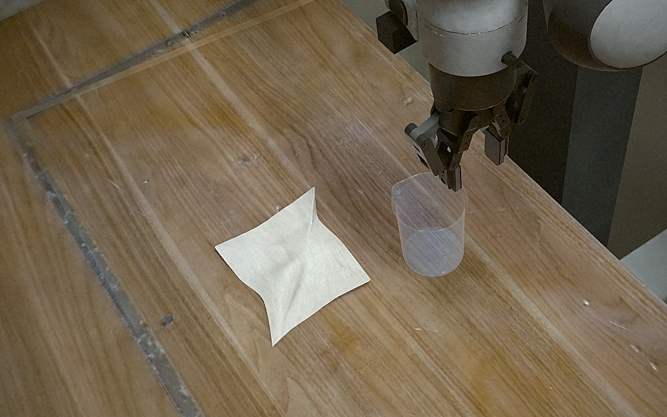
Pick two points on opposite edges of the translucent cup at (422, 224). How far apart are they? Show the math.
True size ≈ 6.9 cm
Edges: (398, 224), (464, 224)
Size in the image = 464 − 398 = 66 px
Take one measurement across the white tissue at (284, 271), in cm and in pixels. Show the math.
True size ≈ 11.4 cm
Edges: (254, 290), (339, 239)
Size in the image = √((339 − 254)² + (290 − 239)²) = 99 px
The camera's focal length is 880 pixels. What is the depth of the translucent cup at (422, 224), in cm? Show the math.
Depth = focal length × true size / size in the image = 880 × 6.9 / 66 = 92.0 cm
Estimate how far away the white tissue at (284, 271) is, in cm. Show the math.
Depth = focal length × true size / size in the image = 880 × 11.4 / 99 = 101.3 cm
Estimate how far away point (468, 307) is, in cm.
94.2
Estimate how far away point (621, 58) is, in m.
0.587
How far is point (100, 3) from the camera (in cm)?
134.4
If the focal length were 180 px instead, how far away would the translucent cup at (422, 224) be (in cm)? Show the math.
Depth = focal length × true size / size in the image = 180 × 6.9 / 66 = 18.8 cm
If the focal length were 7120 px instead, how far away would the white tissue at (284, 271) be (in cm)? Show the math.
Depth = focal length × true size / size in the image = 7120 × 11.4 / 99 = 819.9 cm
